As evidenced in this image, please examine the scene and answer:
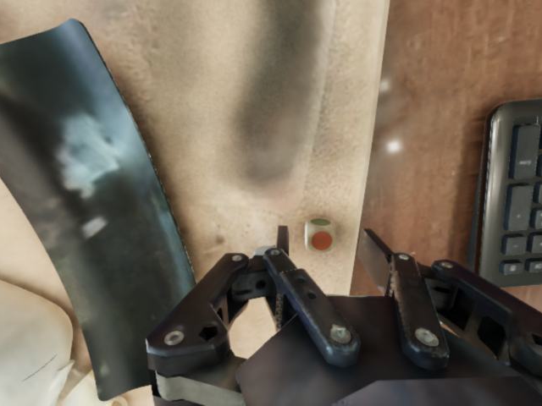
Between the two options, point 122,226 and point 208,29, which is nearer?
point 208,29

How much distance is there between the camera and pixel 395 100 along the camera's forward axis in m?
0.168

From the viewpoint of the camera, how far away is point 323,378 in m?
0.063

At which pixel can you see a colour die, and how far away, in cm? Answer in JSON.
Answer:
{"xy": [318, 228], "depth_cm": 16.8}

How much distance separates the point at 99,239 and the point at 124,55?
0.450 ft

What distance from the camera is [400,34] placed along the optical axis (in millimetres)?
156

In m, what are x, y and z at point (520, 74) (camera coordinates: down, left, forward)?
(-0.090, -0.175, 0.158)

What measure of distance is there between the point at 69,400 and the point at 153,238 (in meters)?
0.163

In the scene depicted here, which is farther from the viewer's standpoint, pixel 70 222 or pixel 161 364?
pixel 70 222

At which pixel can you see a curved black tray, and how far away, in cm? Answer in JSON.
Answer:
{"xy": [86, 227], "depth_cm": 19.4}

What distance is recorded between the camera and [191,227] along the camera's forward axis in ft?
0.645

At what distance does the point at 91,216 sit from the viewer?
0.192 m

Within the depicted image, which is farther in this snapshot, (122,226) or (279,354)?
(122,226)

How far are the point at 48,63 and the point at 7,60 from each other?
23mm

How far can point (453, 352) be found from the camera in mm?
70

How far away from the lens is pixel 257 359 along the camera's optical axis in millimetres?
71

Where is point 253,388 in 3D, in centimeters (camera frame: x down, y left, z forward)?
(4.8, 0.4, 6.2)

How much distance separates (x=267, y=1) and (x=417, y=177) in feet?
0.532

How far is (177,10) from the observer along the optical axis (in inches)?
6.09
